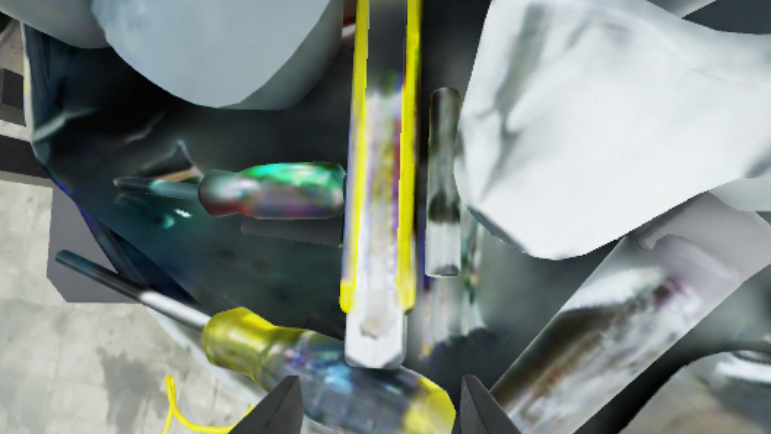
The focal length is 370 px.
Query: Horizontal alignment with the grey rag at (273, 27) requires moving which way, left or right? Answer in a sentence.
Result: For the grey rag at (273, 27), it's left.
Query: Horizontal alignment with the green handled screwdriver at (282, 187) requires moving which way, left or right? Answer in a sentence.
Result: For the green handled screwdriver at (282, 187), it's left.
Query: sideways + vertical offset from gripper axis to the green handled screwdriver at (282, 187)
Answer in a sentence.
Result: Shift 41 mm left and 33 mm up.
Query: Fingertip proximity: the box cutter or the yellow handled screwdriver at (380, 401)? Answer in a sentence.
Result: The yellow handled screwdriver is nearest.
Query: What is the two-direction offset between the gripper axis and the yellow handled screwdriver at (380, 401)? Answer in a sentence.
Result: You'd move 2 mm left and 27 mm down.
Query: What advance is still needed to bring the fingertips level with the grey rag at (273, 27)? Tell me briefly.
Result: 70 mm in the pointing direction.
